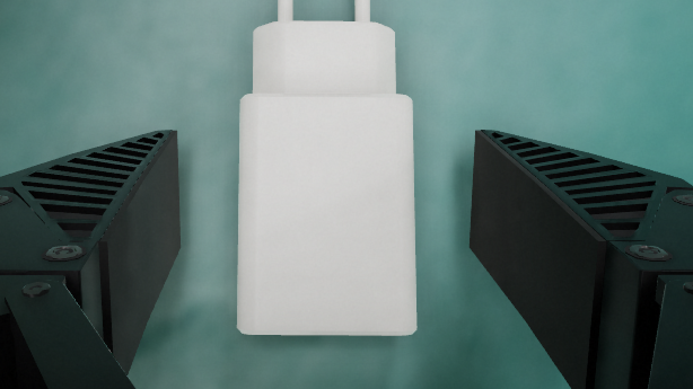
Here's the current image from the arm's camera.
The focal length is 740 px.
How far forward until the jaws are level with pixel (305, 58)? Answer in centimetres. 0.6
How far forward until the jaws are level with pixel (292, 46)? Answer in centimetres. 0.7
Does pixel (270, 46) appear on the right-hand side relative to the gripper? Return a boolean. False
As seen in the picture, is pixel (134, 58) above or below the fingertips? Above
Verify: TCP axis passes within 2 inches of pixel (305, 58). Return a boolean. True
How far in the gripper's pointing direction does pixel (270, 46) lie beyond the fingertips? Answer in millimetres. 8
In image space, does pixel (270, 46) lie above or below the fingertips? Above
